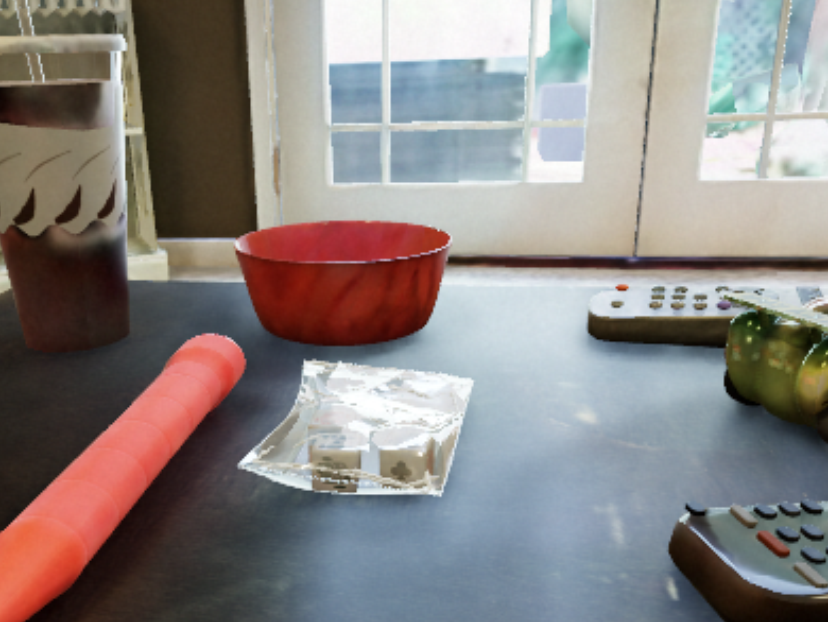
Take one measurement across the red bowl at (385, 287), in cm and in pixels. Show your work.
Actual span ≈ 10.1 cm
Edges: (246, 283), (441, 283)
Span in pixels = 441 − 246 = 195 px
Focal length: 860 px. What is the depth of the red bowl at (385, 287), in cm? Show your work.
Depth = focal length × actual span ÷ span in pixels = 860 × 10.1 ÷ 195 = 44.5 cm
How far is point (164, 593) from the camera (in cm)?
24.9
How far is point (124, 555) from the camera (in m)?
0.27
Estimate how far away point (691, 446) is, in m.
0.33
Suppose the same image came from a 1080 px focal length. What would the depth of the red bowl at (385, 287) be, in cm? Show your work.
Depth = focal length × actual span ÷ span in pixels = 1080 × 10.1 ÷ 195 = 55.9 cm
